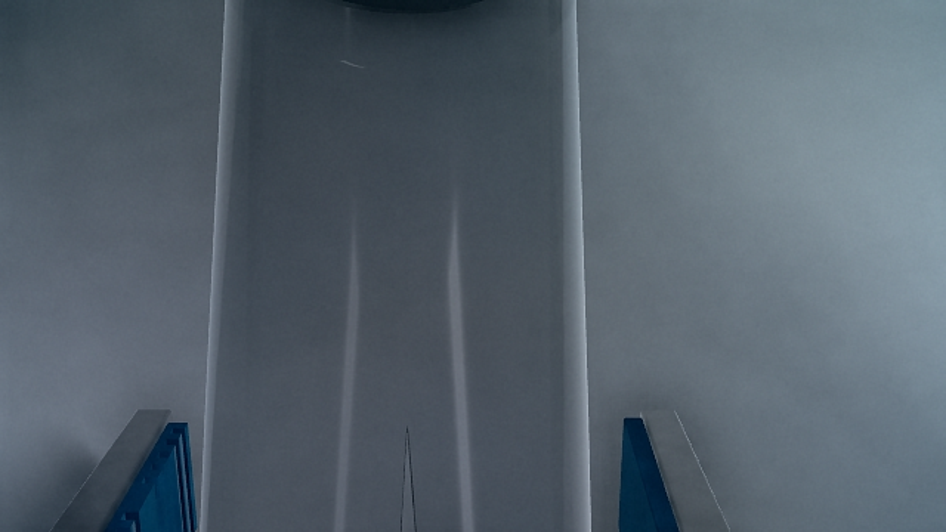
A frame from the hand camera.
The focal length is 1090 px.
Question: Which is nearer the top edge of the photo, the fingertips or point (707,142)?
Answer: point (707,142)

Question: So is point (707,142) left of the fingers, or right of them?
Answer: right

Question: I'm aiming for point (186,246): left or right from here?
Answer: left

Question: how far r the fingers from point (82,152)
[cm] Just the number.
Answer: 10.0

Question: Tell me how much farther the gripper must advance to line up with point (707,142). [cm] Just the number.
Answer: 5.8

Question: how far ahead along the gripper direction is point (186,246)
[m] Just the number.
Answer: 0.046

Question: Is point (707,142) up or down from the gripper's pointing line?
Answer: up

